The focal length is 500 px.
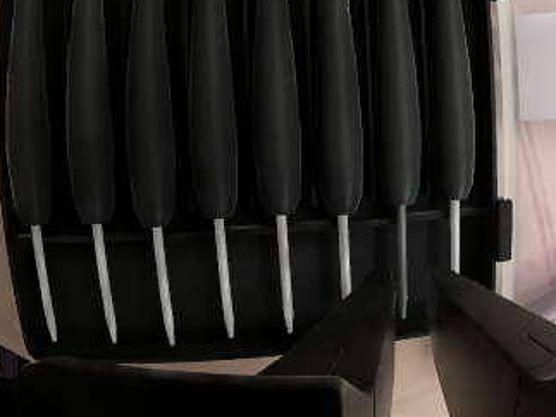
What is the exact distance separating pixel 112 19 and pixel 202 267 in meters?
0.062

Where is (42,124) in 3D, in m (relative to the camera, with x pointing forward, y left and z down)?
(0.103, 0.053, -0.017)

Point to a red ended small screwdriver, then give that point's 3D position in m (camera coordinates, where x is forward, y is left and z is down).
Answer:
(451, 119), at (0.107, -0.039, -0.020)

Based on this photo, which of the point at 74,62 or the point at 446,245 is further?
the point at 446,245

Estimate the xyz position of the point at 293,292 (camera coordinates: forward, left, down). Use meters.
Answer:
(0.121, -0.004, 0.020)

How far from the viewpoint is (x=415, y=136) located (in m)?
0.107

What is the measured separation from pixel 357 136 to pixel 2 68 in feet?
0.273

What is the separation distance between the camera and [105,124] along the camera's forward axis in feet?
0.339

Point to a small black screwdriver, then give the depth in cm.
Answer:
(391, 42), 10.4 cm

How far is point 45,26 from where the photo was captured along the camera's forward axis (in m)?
0.105

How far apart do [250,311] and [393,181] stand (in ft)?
0.153

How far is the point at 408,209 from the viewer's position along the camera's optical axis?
0.120 meters

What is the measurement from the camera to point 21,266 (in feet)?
0.365

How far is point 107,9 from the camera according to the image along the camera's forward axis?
10.6 cm

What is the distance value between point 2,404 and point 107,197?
31.9 cm

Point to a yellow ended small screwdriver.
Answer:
(145, 168)

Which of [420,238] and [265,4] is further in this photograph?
[420,238]

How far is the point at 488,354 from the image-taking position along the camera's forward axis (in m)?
0.063

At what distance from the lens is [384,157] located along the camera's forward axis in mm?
110

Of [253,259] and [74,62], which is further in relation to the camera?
[253,259]

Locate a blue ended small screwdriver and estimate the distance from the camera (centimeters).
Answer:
(95, 180), 10.3 centimeters
